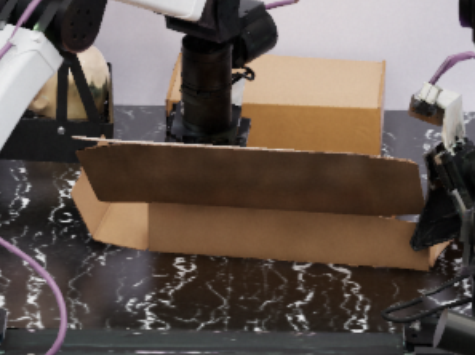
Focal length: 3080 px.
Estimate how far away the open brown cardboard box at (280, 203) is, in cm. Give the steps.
Actual size ≈ 40.1 cm
Edge pixels: (72, 189), (420, 214)
Size in pixels = √((420 - 72)² + (214 - 189)²) = 349 px
Depth = focal length · actual size / size in pixels = 3080 · 40.1 / 349 = 353.9 cm
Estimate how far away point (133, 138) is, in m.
3.77
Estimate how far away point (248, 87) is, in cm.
377.2
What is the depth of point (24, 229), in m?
3.49
